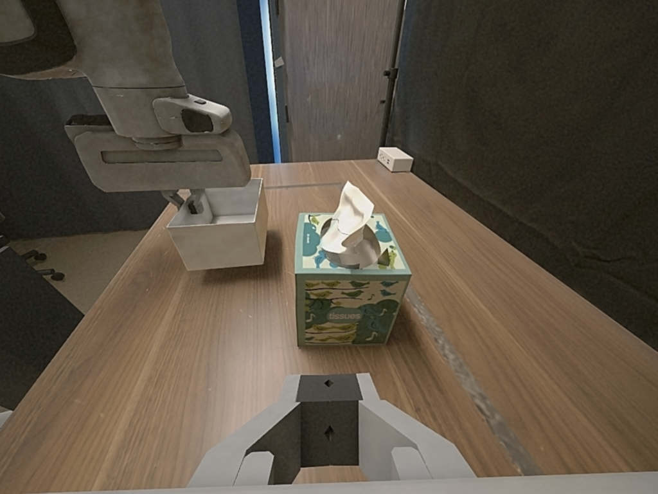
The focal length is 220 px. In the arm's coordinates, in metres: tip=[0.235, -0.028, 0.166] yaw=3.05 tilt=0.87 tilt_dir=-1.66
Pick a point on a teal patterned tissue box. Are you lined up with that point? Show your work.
Teal patterned tissue box: pixel (335, 316)
Going straight down, the gripper lands at: (324, 473)
Gap right in the picture ≈ 0.013 m
Gap up in the picture ≈ 0.114 m
Picture right, in the arm's axes = (cos(yaw), sin(yaw)) = (cos(3.05), sin(3.05)) = (-0.996, 0.091)
Picture up, in the arm's axes = (-sin(yaw), cos(yaw)) = (-0.091, -0.996)
Move = gap right × picture right + gap up × picture up = 0.013 × (-0.996, 0.091) + 0.114 × (-0.091, -0.996) = (-0.023, -0.112) m
Target = tip + move = (0.235, -0.028) + (-0.023, -0.112) = (0.212, -0.140) m
Distance to move = √((-0.023)² + (-0.112)²) = 0.114 m
Lined up (within 0.02 m)? 0.114 ≥ 0.02, so no
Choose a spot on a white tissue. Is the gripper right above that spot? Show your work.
White tissue: pixel (333, 236)
Going straight down, the gripper lands at: (324, 473)
Gap right in the picture ≈ 0.010 m
Gap up in the picture ≈ 0.155 m
Picture right, in the arm's axes = (cos(yaw), sin(yaw)) = (cos(3.05), sin(3.05)) = (-0.996, 0.091)
Picture up, in the arm's axes = (-sin(yaw), cos(yaw)) = (-0.091, -0.996)
Move = gap right × picture right + gap up × picture up = 0.010 × (-0.996, 0.091) + 0.155 × (-0.091, -0.996) = (-0.024, -0.153) m
Target = tip + move = (0.235, -0.028) + (-0.024, -0.153) = (0.211, -0.181) m
Distance to move = √((-0.024)² + (-0.153)²) = 0.155 m
Lined up (within 0.02 m)? 0.155 ≥ 0.02, so no
